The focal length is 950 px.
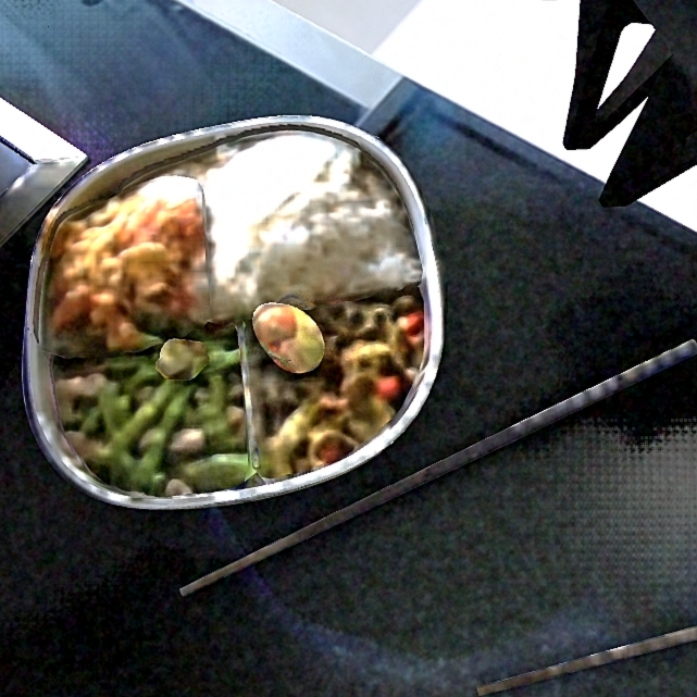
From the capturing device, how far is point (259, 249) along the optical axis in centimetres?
40.4

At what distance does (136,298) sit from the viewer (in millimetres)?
407

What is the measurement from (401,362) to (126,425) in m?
0.116

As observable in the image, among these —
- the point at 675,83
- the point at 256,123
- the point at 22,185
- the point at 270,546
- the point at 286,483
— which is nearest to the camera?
the point at 675,83

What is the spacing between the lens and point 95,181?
436mm

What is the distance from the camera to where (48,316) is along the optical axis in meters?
0.414

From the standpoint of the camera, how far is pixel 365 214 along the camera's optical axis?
0.409m

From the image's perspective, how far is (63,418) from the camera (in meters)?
0.404

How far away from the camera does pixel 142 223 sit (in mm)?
417

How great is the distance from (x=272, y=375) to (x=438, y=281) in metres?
0.080

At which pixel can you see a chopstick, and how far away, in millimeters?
[556, 411], 404 millimeters

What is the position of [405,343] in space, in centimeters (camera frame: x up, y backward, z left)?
(0.2, -39.7, -2.4)

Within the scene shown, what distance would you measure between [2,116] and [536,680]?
39.2 centimetres

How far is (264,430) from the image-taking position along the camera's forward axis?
0.391 m

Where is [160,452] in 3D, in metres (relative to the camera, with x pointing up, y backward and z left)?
(-0.042, -0.389, 0.075)

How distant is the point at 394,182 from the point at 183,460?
151 millimetres

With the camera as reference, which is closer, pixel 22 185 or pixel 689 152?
pixel 689 152

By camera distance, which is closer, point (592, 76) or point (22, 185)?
point (592, 76)
